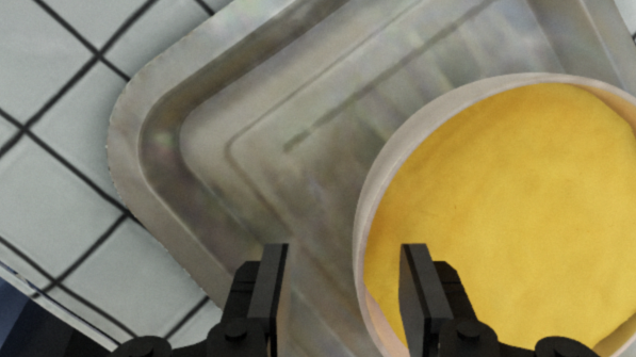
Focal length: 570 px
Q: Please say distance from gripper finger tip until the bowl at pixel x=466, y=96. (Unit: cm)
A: 6.4 cm
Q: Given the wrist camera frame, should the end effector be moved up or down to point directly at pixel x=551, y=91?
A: Up
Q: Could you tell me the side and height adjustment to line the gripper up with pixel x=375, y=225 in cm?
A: Right by 1.1 cm; up by 0.2 cm
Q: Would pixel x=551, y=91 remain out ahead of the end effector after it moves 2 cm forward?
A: Yes
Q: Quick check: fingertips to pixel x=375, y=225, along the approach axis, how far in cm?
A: 3.1 cm
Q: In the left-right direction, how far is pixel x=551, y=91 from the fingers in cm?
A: Right by 6.7 cm
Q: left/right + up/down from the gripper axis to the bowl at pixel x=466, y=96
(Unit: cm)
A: Right by 3.5 cm; up by 4.9 cm
